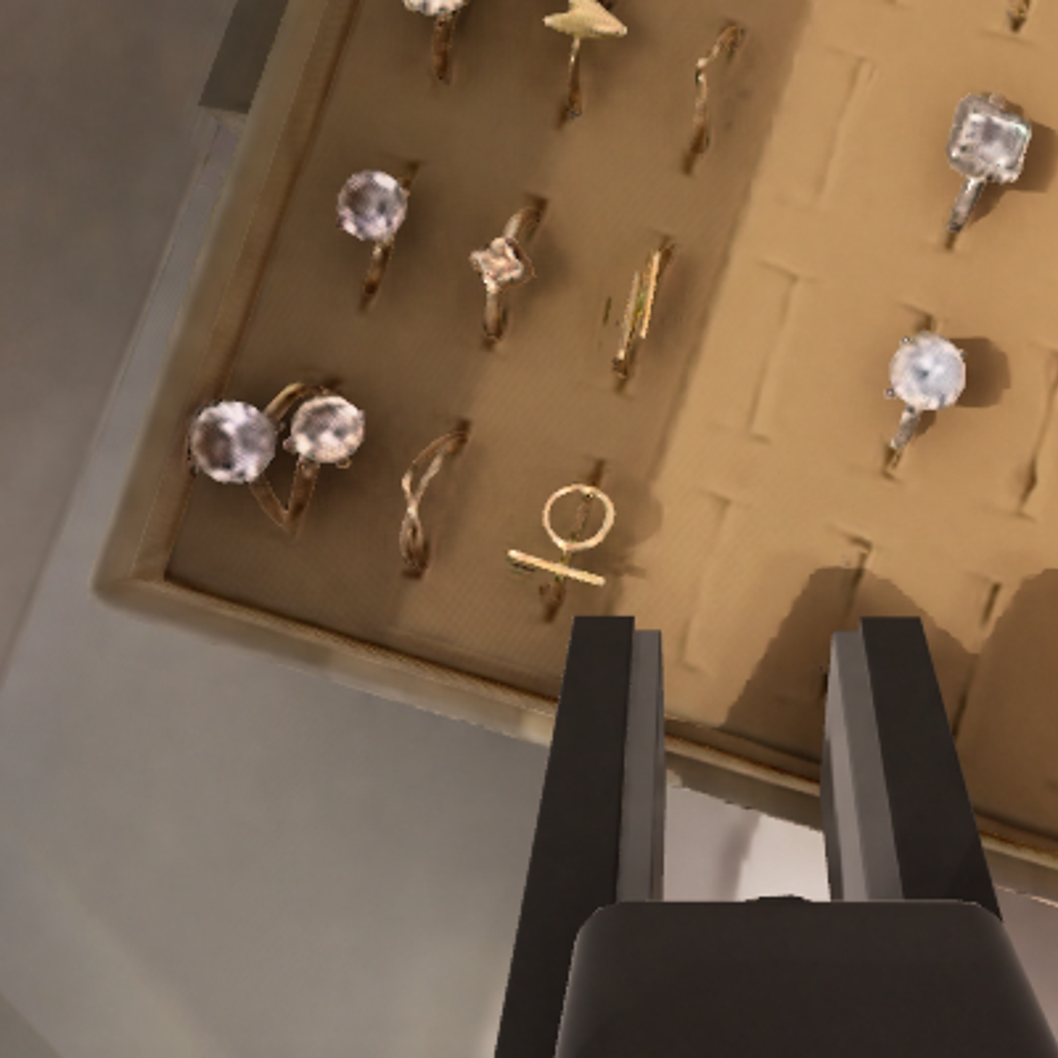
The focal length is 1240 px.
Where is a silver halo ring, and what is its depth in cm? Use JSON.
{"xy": [1001, 136], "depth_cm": 16.9}
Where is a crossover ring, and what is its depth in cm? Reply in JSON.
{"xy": [440, 458], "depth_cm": 17.0}
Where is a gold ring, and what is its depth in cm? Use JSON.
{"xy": [577, 19], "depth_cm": 17.5}
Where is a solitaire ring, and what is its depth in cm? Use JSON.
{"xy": [937, 368], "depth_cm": 16.5}
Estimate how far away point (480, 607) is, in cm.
17.5
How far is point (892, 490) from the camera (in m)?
0.176
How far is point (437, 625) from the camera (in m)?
0.175
